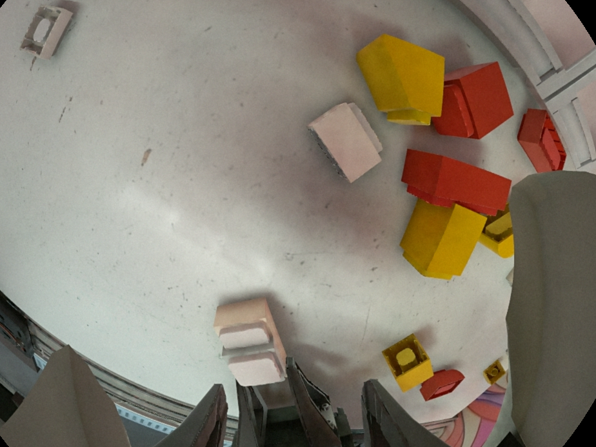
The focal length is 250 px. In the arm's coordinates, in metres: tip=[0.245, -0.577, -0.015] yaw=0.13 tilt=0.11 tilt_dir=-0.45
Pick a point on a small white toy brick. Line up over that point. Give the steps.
Small white toy brick: at (357, 156)
Where the gripper would land: (280, 303)
Gap right in the image ≈ 0.033 m
Gap up in the image ≈ 0.090 m
Image right, in the arm's axes = (cos(yaw), sin(yaw)) = (cos(0.13), sin(0.13)) = (0.992, 0.130)
Image up, in the arm's axes = (-sin(yaw), cos(yaw)) = (-0.130, 0.992)
Move = gap right · image right + gap up · image up = 0.033 · (0.992, 0.130) + 0.090 · (-0.130, 0.992) = (0.021, 0.094) m
Goal = tip + move = (0.245, -0.577) + (0.021, 0.094) = (0.266, -0.483) m
Length of the move = √(0.021² + 0.094²) = 0.096 m
Lined up to begin with (within 0.02 m)? 0.096 ≥ 0.02, so no
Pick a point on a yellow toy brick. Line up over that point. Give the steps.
Yellow toy brick: at (410, 364)
Where the gripper would land: (280, 303)
Gap right in the image ≈ 0.102 m
Gap up in the image ≈ -0.065 m
Image right, in the arm's axes = (cos(yaw), sin(yaw)) = (cos(0.13), sin(0.13)) = (0.992, 0.130)
Image up, in the arm's axes = (-sin(yaw), cos(yaw)) = (-0.130, 0.992)
Move = gap right · image right + gap up · image up = 0.102 · (0.992, 0.130) + (-0.065) · (-0.130, 0.992) = (0.110, -0.051) m
Goal = tip + move = (0.245, -0.577) + (0.110, -0.051) = (0.355, -0.628) m
Length of the move = √(0.110² + (-0.051)²) = 0.121 m
Lined up to begin with (within 0.02 m)? 0.121 ≥ 0.02, so no
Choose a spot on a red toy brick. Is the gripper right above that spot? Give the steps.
Red toy brick: at (481, 188)
Where the gripper would land: (280, 303)
Gap right in the image ≈ 0.101 m
Gap up in the image ≈ 0.082 m
Image right, in the arm's axes = (cos(yaw), sin(yaw)) = (cos(0.13), sin(0.13)) = (0.992, 0.130)
Image up, in the arm's axes = (-sin(yaw), cos(yaw)) = (-0.130, 0.992)
Move = gap right · image right + gap up · image up = 0.101 · (0.992, 0.130) + 0.082 · (-0.130, 0.992) = (0.090, 0.094) m
Goal = tip + move = (0.245, -0.577) + (0.090, 0.094) = (0.335, -0.483) m
Length of the move = √(0.090² + 0.094²) = 0.130 m
Lined up (within 0.02 m)? 0.130 ≥ 0.02, so no
